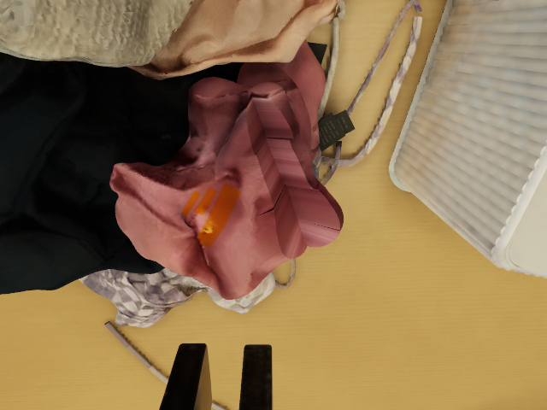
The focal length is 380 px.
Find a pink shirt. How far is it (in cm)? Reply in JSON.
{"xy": [202, 224], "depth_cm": 25.0}
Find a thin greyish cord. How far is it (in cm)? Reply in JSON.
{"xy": [110, 326], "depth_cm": 41.1}
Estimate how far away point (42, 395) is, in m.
0.454
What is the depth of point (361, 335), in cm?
43.4
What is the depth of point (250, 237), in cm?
25.2
